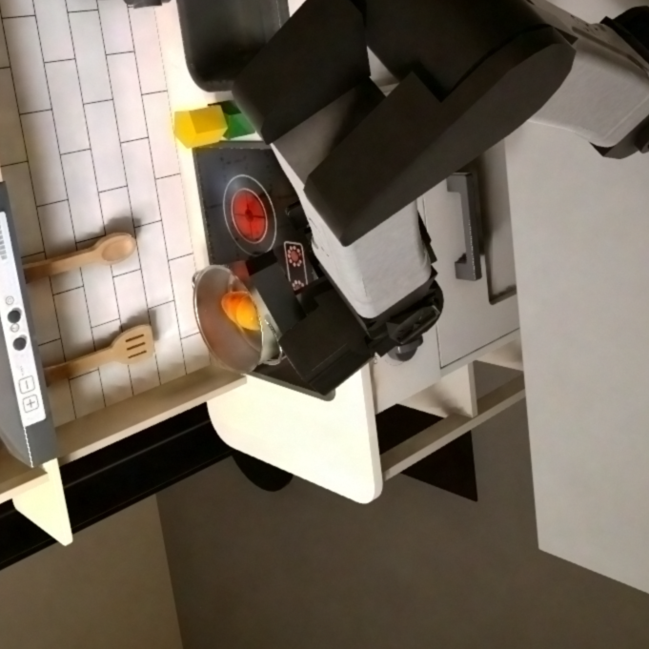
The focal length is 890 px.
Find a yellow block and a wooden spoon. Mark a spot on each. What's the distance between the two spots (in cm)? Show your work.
Yellow block: pixel (191, 130), depth ≈ 87.9 cm
Wooden spoon: pixel (111, 249), depth ≈ 97.9 cm
Offset in the image plane ≈ 15.5 cm
Depth offset = 97.9 - 87.9 = 10.0 cm
Distance = √(offset in the image plane² + depth offset²) = √(15.5² + 10.0²) = 18.4 cm
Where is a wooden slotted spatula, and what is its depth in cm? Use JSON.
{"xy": [118, 346], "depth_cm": 99.1}
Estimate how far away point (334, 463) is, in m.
0.956
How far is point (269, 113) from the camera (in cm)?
39.5
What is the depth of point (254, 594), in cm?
226.5
